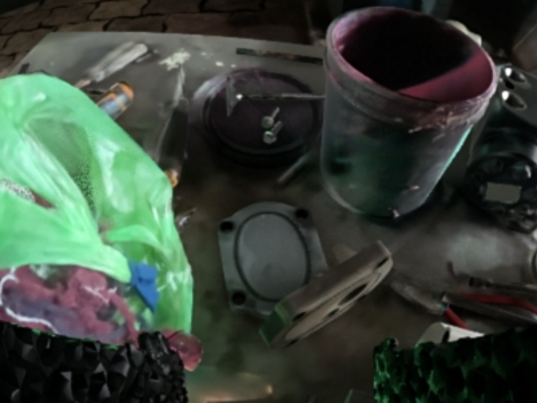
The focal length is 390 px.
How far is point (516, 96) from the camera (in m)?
0.309
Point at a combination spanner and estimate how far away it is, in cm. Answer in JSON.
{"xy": [534, 219], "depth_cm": 32.0}
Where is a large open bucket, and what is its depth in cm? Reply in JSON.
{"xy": [416, 111], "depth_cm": 22.5}
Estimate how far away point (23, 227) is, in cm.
17.2
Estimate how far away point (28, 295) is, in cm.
17.2
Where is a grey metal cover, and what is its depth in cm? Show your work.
Position in the image: (278, 263)
Opposite edges: (224, 272), (319, 242)
Span in the image = sqrt((319 - 224)**2 + (272 - 242)**2) = 100 px
Actual span ~ 7.8 cm
Depth = focal length * actual span / span in the image = 390 * 7.8 / 100 = 30.4 cm
